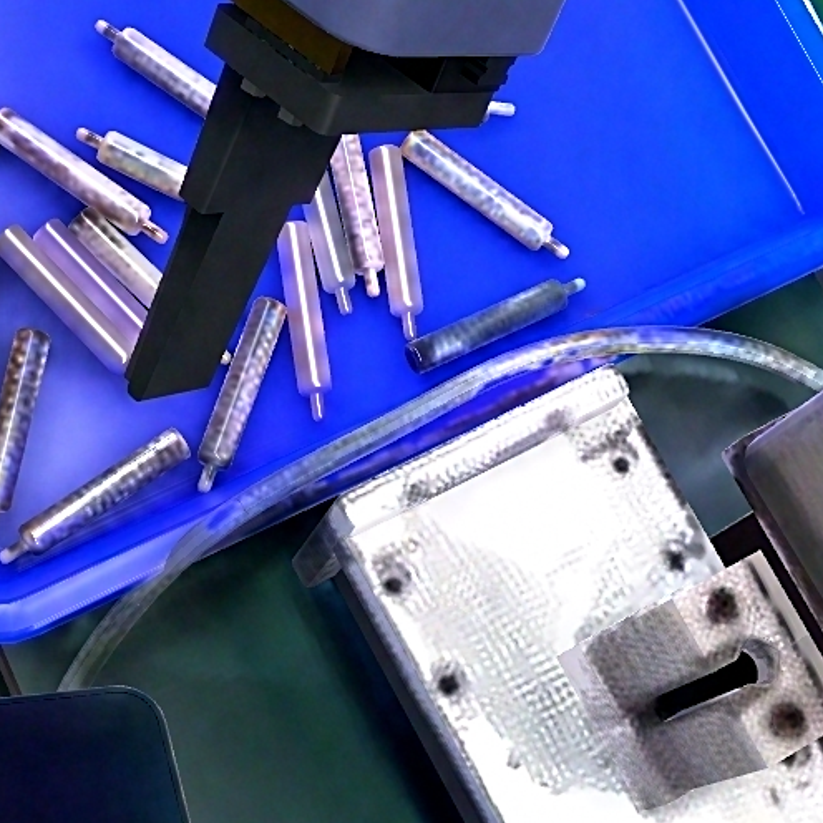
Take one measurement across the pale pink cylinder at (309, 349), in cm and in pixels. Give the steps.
Physical size ≈ 6.5 cm
Opposite edges: (290, 221), (320, 421)
Size in pixels = sqrt((320 - 290)^2 + (421 - 221)^2) = 202 px
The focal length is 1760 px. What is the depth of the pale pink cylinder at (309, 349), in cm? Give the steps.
Depth = focal length * physical size / size in pixels = 1760 * 6.5 / 202 = 56.6 cm
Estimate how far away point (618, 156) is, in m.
0.60
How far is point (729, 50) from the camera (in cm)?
61.2
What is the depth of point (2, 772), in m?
0.36
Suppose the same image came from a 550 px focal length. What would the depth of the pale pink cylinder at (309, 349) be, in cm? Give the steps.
Depth = focal length * physical size / size in pixels = 550 * 6.5 / 202 = 17.7 cm
